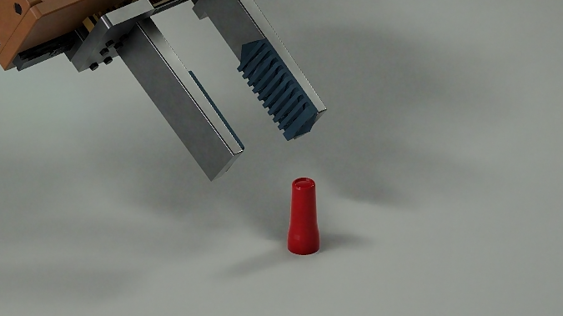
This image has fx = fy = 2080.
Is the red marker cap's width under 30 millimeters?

Yes

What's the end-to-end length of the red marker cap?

34 millimeters

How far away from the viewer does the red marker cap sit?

890 millimeters

